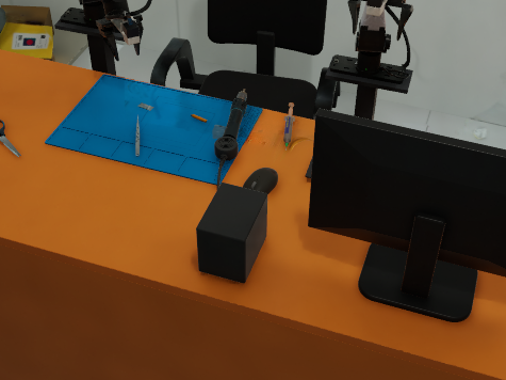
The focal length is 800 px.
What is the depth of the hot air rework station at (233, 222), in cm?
161.8
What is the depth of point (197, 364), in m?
1.766
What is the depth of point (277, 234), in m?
1.724
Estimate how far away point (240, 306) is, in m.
1.582
